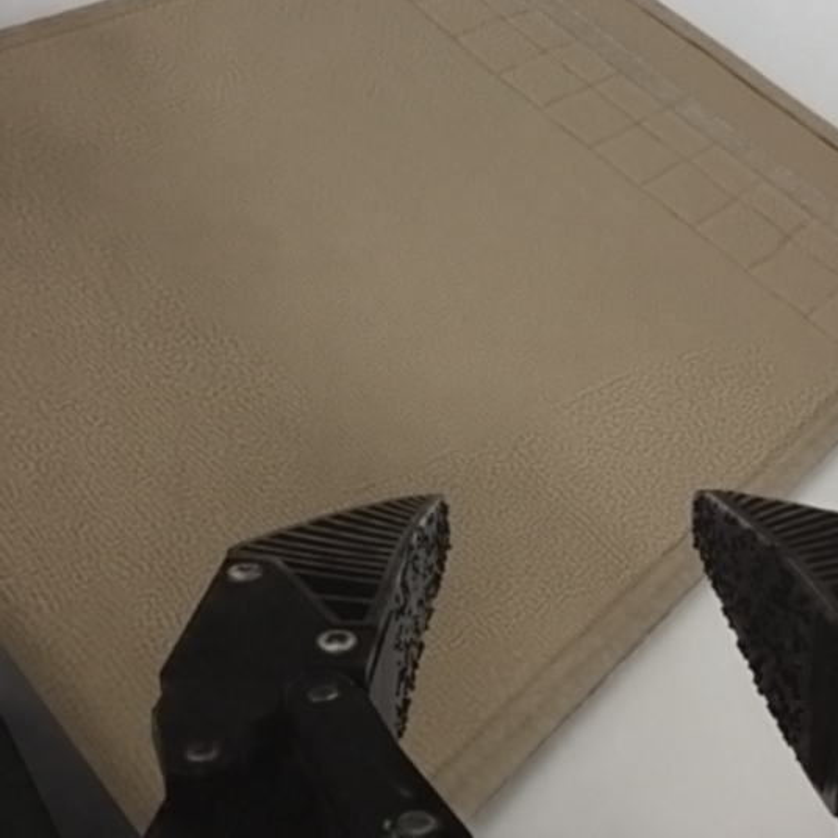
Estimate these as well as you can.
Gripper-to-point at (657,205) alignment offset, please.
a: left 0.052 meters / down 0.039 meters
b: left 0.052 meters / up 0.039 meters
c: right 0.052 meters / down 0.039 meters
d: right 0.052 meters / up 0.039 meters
d: right 0.052 meters / up 0.039 meters

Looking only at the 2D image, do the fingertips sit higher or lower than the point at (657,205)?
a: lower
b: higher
a: lower

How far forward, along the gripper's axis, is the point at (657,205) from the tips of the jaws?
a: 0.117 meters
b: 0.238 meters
b: 0.238 meters

